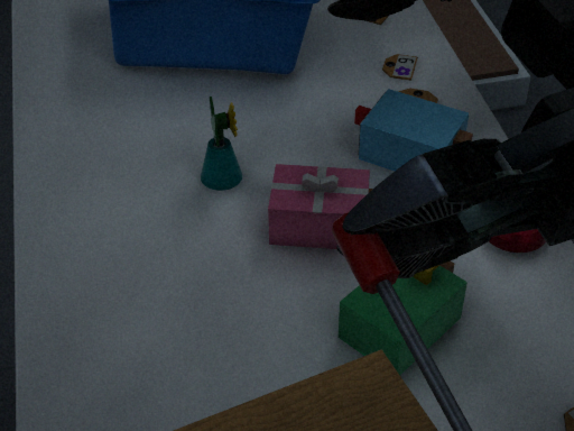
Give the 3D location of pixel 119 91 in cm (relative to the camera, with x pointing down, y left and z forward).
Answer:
(-16.3, 22.0, 124.6)

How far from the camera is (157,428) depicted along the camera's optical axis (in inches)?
34.03

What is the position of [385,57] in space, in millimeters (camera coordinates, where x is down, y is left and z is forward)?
(-216, -134, 1300)

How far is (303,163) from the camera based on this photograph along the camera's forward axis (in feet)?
3.731

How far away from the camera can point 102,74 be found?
1274mm

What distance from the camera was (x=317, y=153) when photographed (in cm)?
115.1

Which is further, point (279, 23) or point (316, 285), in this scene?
point (279, 23)

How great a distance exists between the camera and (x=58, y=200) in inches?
42.96

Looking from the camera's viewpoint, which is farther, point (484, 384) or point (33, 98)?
point (33, 98)

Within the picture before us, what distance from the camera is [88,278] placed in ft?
3.283

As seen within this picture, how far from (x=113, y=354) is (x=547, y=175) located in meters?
0.533

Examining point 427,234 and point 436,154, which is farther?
point 427,234

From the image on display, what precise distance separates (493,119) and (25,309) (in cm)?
61.5

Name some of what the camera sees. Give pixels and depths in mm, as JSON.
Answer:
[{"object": "sunflower", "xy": [219, 127], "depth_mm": 1059}, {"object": "rod", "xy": [372, 254], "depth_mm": 489}, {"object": "purple flower tag", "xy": [403, 71], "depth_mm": 1270}, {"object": "pink box", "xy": [340, 188], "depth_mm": 1023}, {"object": "vase", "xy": [216, 174], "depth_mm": 1091}]

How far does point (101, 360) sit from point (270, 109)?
0.434m

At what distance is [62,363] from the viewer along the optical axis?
3.016 ft

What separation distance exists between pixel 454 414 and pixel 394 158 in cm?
68.3

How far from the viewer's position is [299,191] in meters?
1.019
